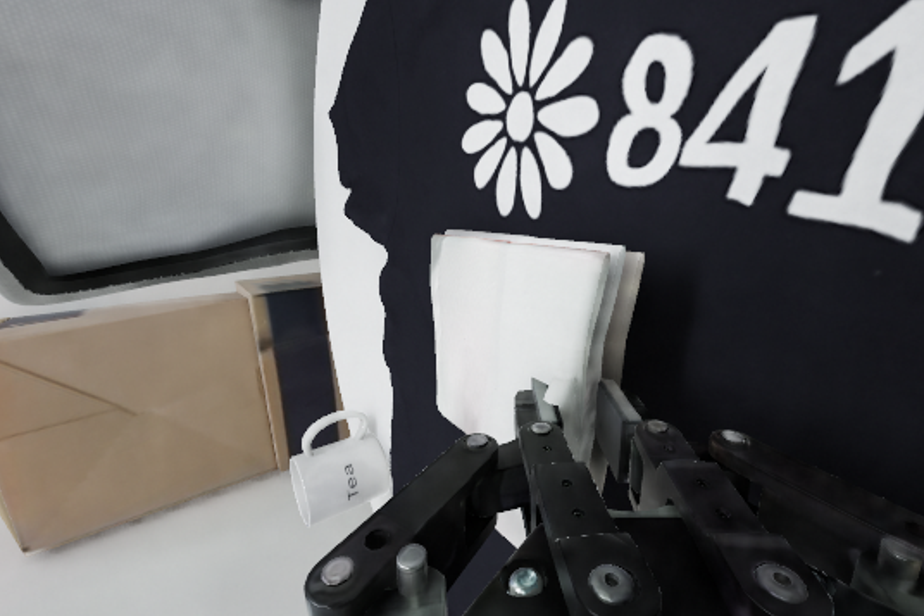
Aiming the tool tip at the white mug at (321, 470) without moving forward requires nine inches left and nine inches down.
Depth-wise, along the approach, the white mug at (321, 470) lies in front of the fingers by ten inches.
